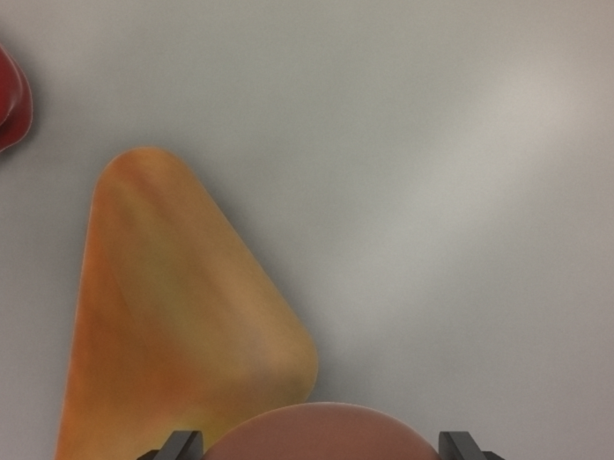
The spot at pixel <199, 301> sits 173 mm from the camera.
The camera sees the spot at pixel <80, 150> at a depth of 224 mm.
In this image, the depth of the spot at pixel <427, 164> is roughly 222 mm.
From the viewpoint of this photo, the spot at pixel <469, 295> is 225 mm away.
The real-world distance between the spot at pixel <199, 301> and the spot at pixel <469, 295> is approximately 113 mm.
